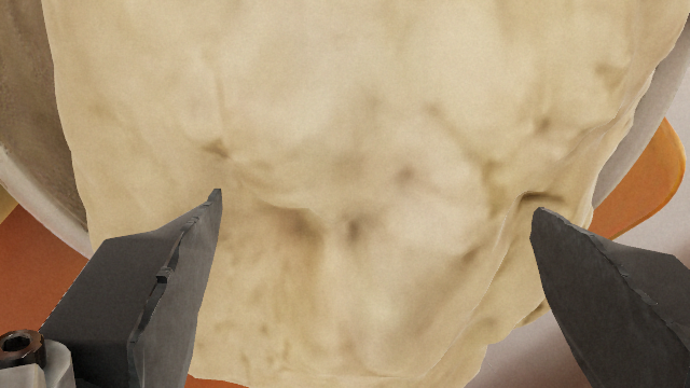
Is the spot at (642, 109) on the gripper's line, within 3.6 centimetres? (yes/no) -> No.
Lateral shift needed to align the end effector with the spot at (46, 73)? (Unit: centimeters) Digits only. Use signs: + is right. -> -10.3
The spot at (82, 207) — left of the gripper or not? (yes/no) -> Yes.
In the approach direction, what's the distance between the fingertips and the spot at (82, 207)? (Unit: centimeters) Digits only. -> 6.9
Vertically, in the gripper's view, how far is the spot at (46, 73) from the jaws' center line? (Unit: centimeters) Digits only. Positive means up. -> 1.3
